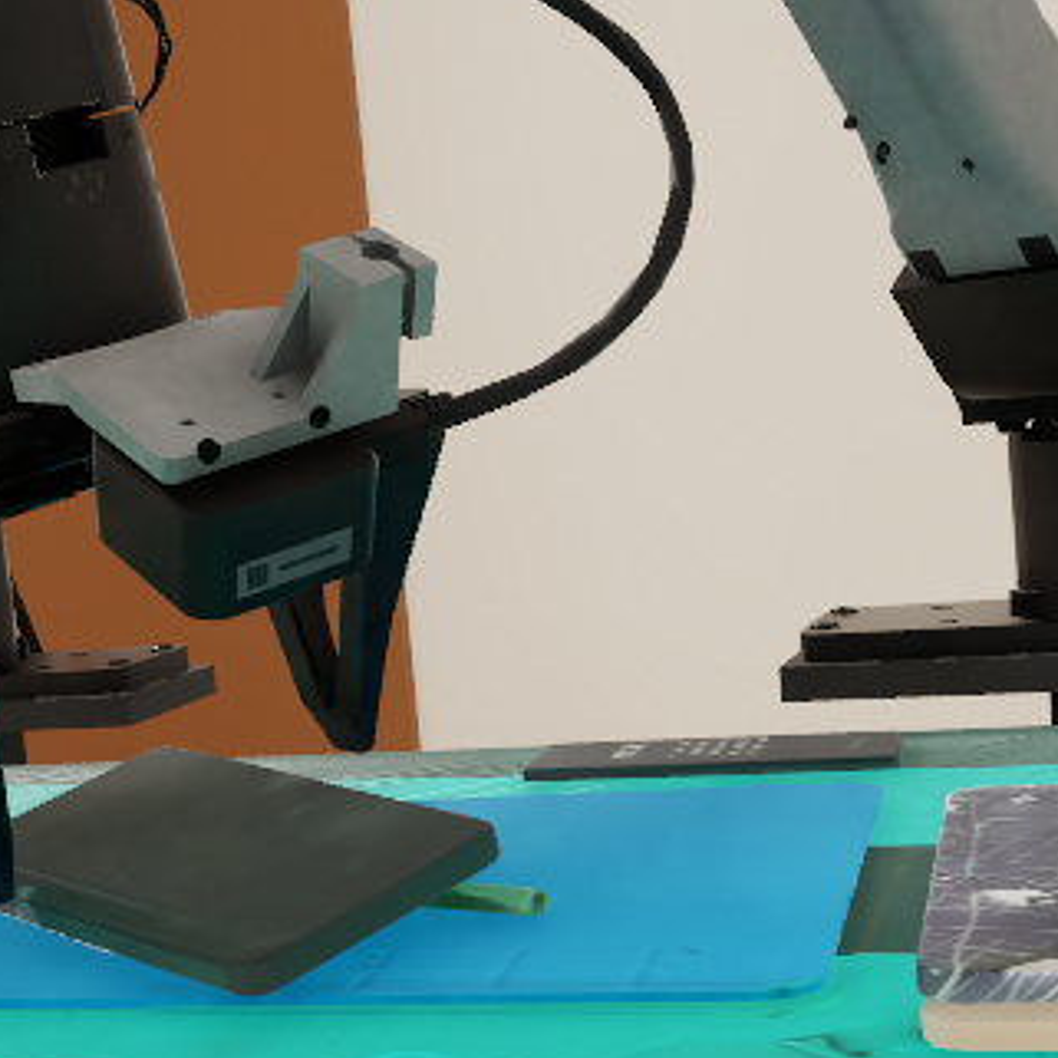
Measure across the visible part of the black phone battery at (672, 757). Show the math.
Actual span ≈ 10.5 cm
Edges: (531, 763), (902, 749)
Span in the image = √((902 - 531)² + (763 - 749)²) = 371 px
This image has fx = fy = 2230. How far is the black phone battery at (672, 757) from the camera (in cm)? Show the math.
Depth = focal length × actual span / span in the image = 2230 × 10.5 / 371 = 63.1 cm
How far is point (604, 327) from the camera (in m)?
0.459
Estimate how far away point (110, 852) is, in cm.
52.1
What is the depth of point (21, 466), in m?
0.451
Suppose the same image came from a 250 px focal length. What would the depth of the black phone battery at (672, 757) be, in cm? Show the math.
Depth = focal length × actual span / span in the image = 250 × 10.5 / 371 = 7.1 cm
